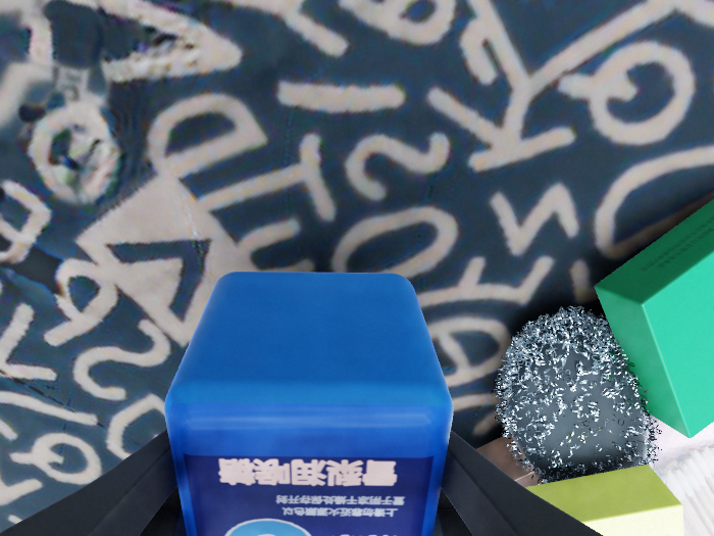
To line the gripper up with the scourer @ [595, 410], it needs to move 93 mm right.
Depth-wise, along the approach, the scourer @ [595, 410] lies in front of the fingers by 42 mm.
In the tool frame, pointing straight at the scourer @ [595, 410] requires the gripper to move down.
